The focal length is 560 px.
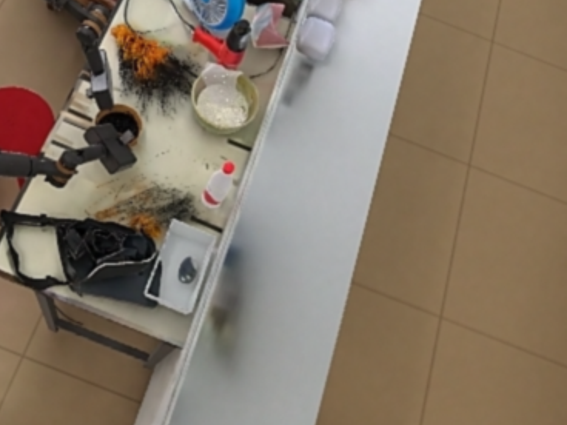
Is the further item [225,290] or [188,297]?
[188,297]

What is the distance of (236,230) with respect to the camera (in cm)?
144.5

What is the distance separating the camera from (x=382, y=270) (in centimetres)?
265.9

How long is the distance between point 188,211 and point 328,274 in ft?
1.503

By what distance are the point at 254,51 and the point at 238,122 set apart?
309 millimetres

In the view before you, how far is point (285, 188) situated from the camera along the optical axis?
153.4cm

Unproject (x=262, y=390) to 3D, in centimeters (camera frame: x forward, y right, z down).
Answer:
(132.3, -5.1, 41.5)

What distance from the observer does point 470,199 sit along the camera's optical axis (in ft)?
9.669

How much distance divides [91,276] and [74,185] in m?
0.302

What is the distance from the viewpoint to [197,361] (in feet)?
4.252

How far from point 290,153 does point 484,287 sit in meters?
1.574

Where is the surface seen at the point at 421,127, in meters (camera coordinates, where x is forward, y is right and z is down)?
(3.016, 0.654, -0.419)

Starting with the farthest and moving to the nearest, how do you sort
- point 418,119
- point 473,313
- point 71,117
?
point 418,119 → point 473,313 → point 71,117

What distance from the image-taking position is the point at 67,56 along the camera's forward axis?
8.316ft

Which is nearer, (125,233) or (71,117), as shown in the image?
(125,233)

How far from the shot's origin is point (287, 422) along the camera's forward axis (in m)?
1.316

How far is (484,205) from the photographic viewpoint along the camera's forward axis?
2.959m

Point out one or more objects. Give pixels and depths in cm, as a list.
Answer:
- blue desk fan (227, 2): 175.3 cm
- red heat gun (234, 48): 172.1 cm
- white open box (179, 233): 161.6 cm
- black shoulder bag (131, 282): 150.3 cm
